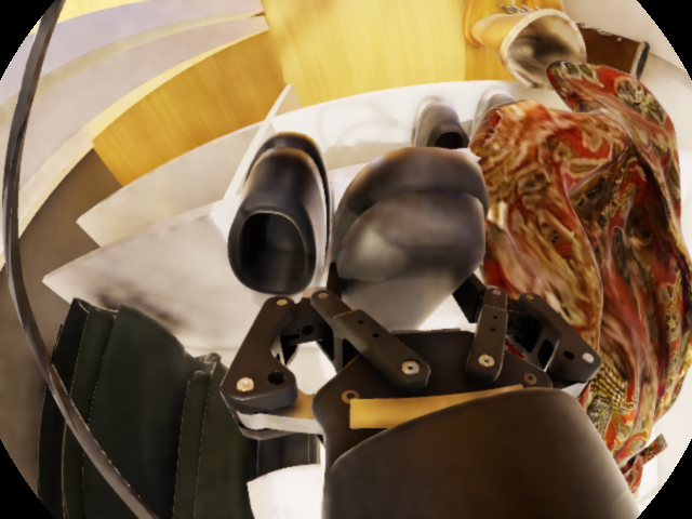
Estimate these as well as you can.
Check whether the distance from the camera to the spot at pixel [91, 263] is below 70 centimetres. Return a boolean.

True

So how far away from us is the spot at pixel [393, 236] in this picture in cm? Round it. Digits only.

10

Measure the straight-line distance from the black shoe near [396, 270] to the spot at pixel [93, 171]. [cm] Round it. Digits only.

98

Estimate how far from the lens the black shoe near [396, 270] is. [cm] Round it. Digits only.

12

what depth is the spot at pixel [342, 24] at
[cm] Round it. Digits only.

40

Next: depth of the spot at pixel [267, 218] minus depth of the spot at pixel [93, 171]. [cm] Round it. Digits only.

-35

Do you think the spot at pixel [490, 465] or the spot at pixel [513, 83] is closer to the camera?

spot at pixel [490, 465]

